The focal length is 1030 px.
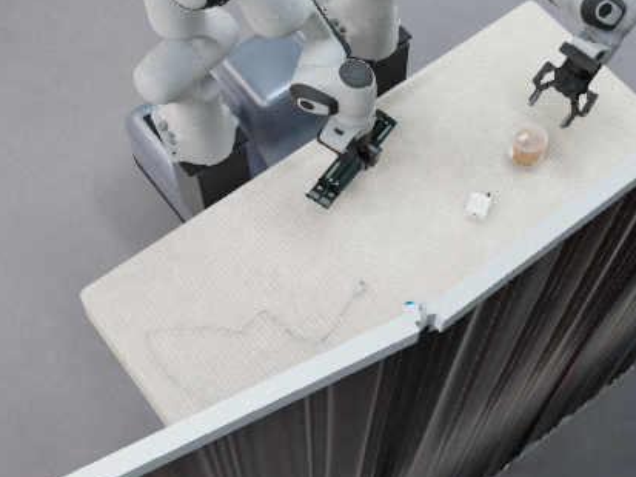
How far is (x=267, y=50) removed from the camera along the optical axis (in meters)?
2.535

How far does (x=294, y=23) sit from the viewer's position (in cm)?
193.5

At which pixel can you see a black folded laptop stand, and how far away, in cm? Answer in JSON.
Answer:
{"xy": [339, 176], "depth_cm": 233.7}

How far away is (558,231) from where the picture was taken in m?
1.148

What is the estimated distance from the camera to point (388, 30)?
98.00 inches

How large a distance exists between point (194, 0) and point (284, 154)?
0.854 meters

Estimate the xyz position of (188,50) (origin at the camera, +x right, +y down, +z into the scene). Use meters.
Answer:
(-0.264, -0.385, 2.101)

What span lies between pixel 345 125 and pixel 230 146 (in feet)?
1.230

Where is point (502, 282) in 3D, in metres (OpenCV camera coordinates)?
(0.206, 0.049, 1.141)

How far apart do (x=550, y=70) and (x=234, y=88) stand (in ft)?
2.524

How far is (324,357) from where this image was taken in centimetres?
108.6

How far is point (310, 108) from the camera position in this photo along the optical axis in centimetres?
212.6

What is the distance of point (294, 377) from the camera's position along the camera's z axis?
1076mm

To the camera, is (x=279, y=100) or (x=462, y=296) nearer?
(x=462, y=296)

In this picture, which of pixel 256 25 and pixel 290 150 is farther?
pixel 290 150

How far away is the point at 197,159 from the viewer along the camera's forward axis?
2405mm

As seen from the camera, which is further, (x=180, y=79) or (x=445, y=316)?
(x=180, y=79)

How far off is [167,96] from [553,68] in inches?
33.85
